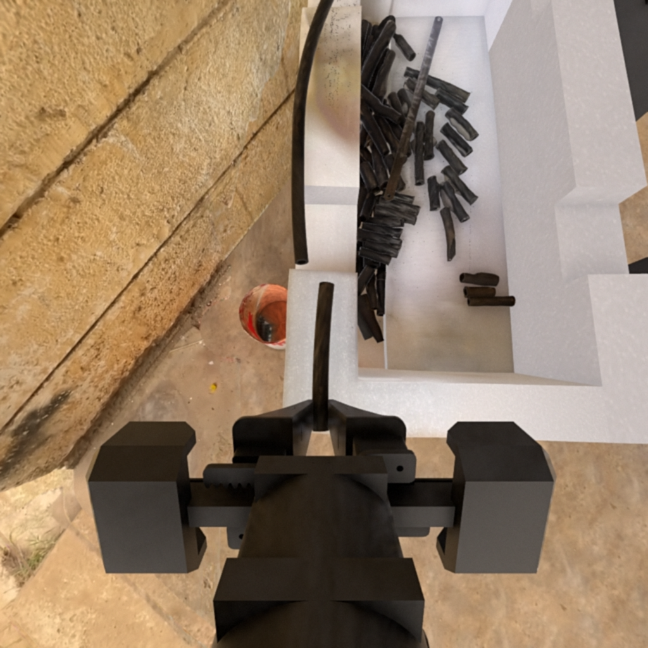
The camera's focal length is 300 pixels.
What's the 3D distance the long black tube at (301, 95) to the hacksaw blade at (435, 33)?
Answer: Approx. 303 mm
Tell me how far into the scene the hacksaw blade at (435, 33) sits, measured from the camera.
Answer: Approx. 419 mm
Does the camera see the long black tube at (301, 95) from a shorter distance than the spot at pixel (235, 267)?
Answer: Yep
